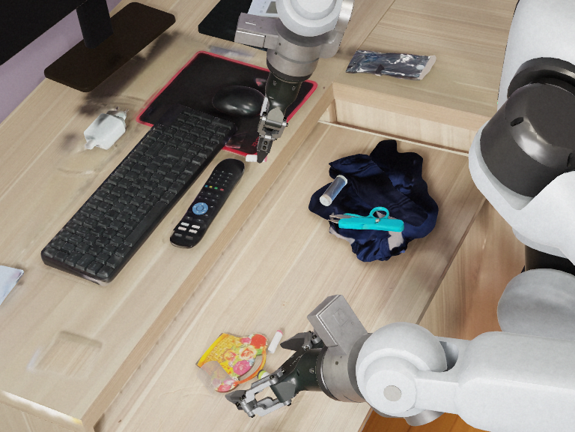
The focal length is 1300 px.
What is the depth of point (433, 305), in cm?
250.7
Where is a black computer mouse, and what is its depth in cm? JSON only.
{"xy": [236, 103], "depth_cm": 214.5}
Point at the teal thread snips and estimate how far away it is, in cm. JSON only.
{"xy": [373, 224], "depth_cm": 201.8}
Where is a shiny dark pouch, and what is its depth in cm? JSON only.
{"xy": [404, 70], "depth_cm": 219.6}
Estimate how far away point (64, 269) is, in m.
1.934
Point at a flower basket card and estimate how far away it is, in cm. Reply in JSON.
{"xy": [226, 353], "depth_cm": 189.6}
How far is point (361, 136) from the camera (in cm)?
222.6
